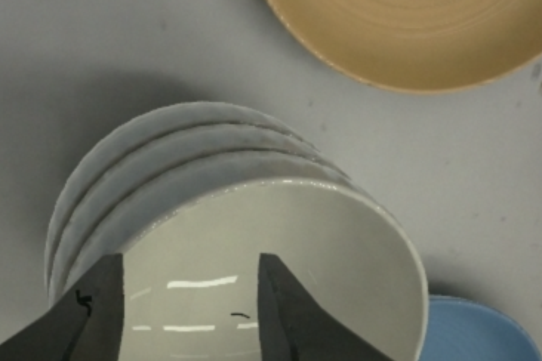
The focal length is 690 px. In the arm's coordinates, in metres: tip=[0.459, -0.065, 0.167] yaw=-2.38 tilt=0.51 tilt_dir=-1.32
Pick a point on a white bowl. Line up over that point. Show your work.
White bowl: pixel (194, 114)
Going straight down, the gripper lands at: (92, 60)
Offset right in the image ≈ 0.027 m
Offset up in the image ≈ -0.006 m
Image right, in the arm's axes = (cos(yaw), sin(yaw)) = (cos(-2.38), sin(-2.38)) = (-0.724, -0.690)
Image up, in the arm's axes = (-sin(yaw), cos(yaw)) = (0.690, -0.724)
Move = offset right × image right + offset up × image up = 0.027 × (-0.724, -0.690) + (-0.006) × (0.690, -0.724) = (-0.024, -0.014) m
Target = tip + move = (0.459, -0.065) + (-0.024, -0.014) = (0.435, -0.079) m
Length of the move = √((-0.024)² + (-0.014)²) = 0.028 m
Already lined up (within 0.02 m)? 0.028 ≥ 0.02, so no
